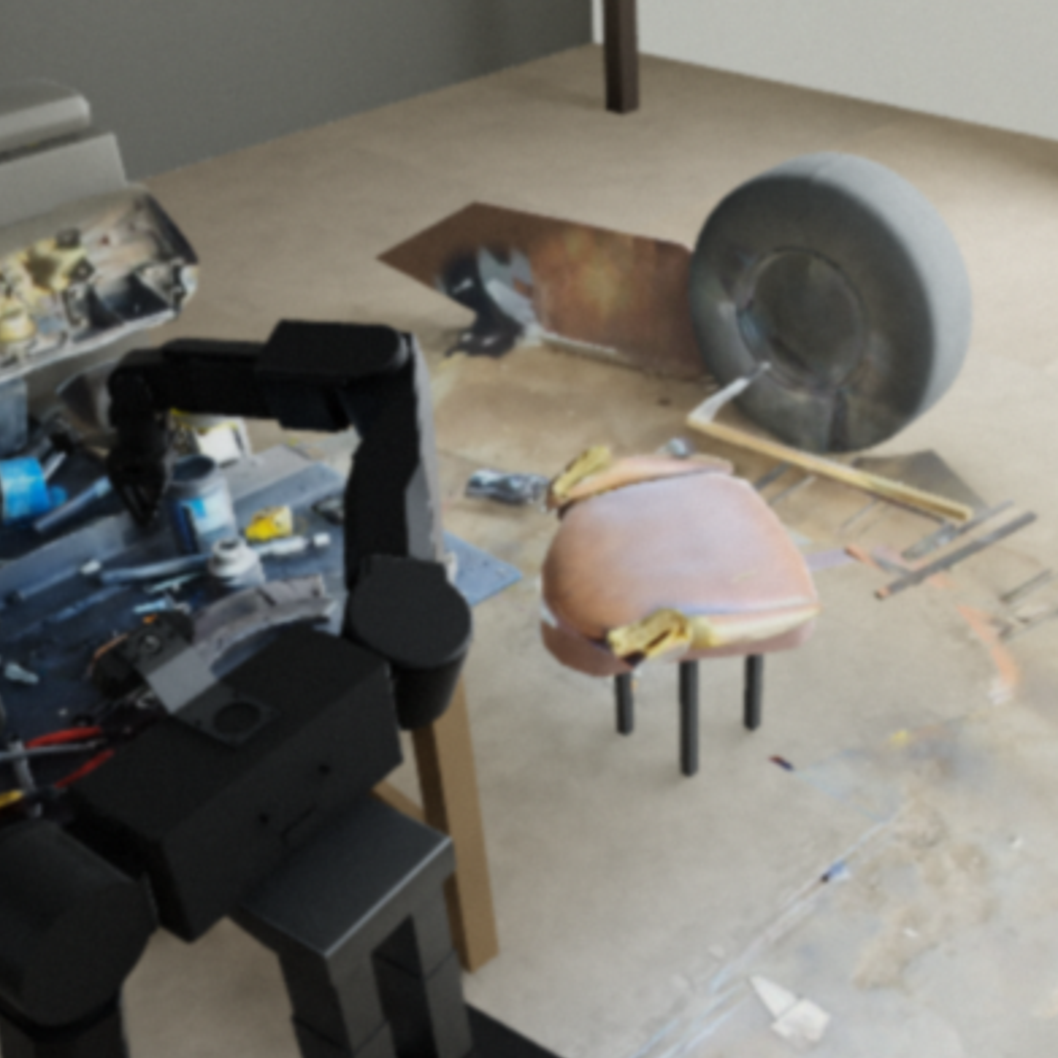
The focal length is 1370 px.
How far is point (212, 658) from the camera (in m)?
1.59
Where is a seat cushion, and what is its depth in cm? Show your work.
Pixel: (599, 602)
Edge pixels: (541, 570), (787, 534)
Apparent size = √((787 - 541)² + (570 - 534)²) = 249 px
True size ≈ 41.8 cm
Depth = focal length × true size / apparent size = 1370 × 41.8 / 249 = 230.0 cm
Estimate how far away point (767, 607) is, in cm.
221.4
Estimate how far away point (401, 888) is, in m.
1.14
